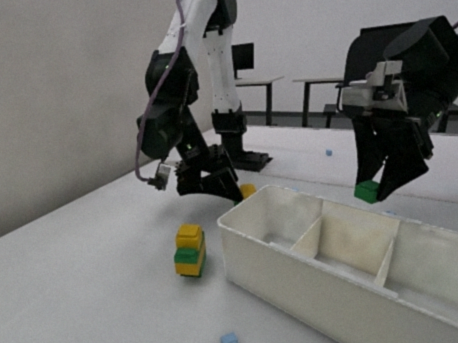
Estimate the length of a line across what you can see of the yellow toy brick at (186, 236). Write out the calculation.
True span ~ 3.7 cm
Edges: (176, 235), (201, 238)
Span in pixels = sqrt((201 - 176)**2 + (238 - 235)**2) = 25 px
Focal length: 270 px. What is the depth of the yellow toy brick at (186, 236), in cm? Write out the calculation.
Distance from the camera = focal length * true span / span in pixels = 270 * 3.7 / 25 = 40.0 cm
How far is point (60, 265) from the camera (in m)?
0.454
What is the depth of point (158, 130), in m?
0.425
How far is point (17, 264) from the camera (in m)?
0.468
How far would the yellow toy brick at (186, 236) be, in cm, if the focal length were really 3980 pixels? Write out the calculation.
Distance from the camera = focal length * true span / span in pixels = 3980 * 3.7 / 25 = 589.0 cm
